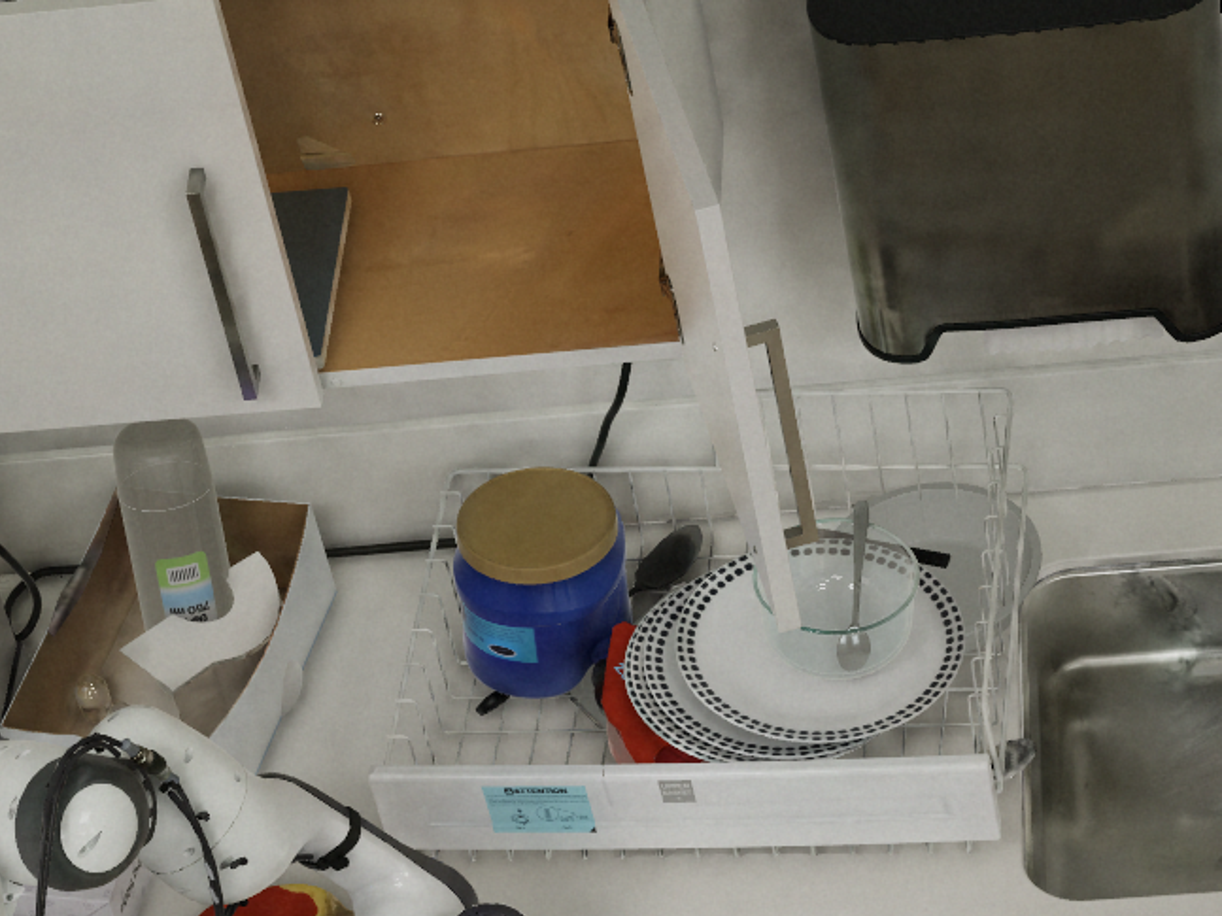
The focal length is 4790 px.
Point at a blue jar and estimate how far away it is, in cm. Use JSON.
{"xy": [503, 646], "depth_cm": 446.6}
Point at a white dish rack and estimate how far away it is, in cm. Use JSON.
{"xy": [852, 813], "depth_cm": 423.6}
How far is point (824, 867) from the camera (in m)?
4.30
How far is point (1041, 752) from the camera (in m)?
4.52
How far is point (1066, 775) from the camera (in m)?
4.51
